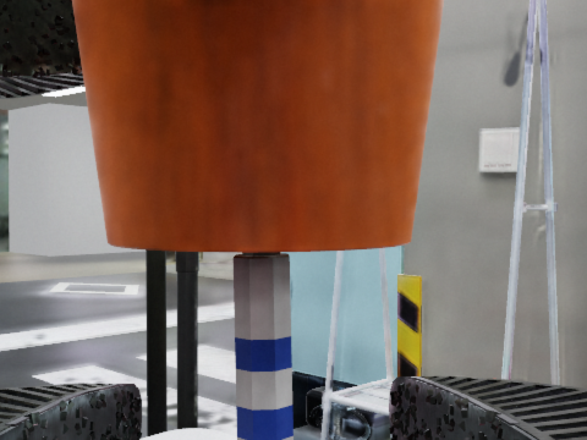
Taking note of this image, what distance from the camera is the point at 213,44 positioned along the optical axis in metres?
0.10

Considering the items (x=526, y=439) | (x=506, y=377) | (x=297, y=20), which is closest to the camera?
(x=526, y=439)

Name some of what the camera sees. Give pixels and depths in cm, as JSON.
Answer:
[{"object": "striped stick", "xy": [269, 390], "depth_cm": 12.1}, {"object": "rack", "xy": [550, 258], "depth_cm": 193.2}]

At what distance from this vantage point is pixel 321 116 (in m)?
0.10

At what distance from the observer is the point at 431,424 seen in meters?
0.10

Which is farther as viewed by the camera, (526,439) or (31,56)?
(31,56)

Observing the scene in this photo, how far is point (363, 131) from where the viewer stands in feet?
0.34

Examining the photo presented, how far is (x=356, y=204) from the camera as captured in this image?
10.4 cm

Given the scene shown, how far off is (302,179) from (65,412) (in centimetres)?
4.1

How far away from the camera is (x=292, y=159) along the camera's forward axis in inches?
3.92

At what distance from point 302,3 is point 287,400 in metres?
0.06

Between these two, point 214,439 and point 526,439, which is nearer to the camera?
point 526,439

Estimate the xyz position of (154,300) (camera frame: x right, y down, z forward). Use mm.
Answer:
(-364, 210, 2028)

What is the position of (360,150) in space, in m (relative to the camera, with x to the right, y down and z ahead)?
(0.009, -0.009, 0.103)

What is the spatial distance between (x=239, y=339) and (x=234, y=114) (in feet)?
0.13

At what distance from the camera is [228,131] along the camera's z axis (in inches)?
3.88

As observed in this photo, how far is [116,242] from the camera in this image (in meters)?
0.11
